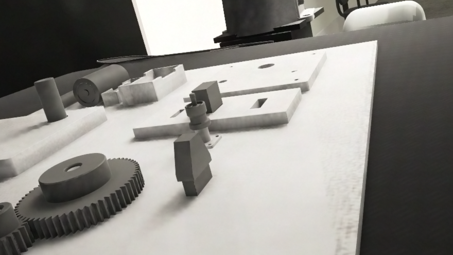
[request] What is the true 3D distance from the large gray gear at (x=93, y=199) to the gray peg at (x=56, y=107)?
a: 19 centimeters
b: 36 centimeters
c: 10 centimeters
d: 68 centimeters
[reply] a
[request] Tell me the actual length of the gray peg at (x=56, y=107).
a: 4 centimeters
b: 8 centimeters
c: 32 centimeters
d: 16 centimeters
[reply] a
